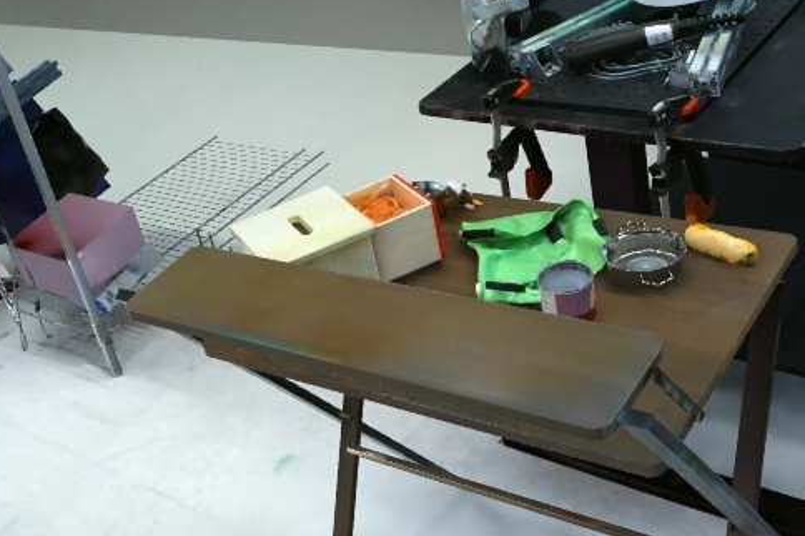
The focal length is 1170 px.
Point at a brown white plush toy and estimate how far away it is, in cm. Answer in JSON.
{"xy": [451, 198], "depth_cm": 166.3}
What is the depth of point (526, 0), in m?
1.77
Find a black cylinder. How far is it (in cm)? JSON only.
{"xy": [616, 45], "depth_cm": 175.9}
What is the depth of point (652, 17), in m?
1.91
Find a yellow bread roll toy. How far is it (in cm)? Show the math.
Location: (706, 238)
Edges: (685, 231), (756, 259)
Size in pixels = sqrt((756 - 685)**2 + (259 - 231)**2) = 76 px
Physical size ~ 9.8 cm
Distance from the camera = focal length * physical size / size in pixels = 1170 * 9.8 / 76 = 150.9 cm
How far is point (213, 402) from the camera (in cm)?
266.0
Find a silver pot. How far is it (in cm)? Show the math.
Location: (644, 253)
Edges: (602, 246), (681, 266)
Size in pixels = sqrt((681 - 602)**2 + (266 - 246)**2) = 81 px
Physical size ~ 10.0 cm
Distance from the camera = focal length * physical size / size in pixels = 1170 * 10.0 / 81 = 144.4 cm
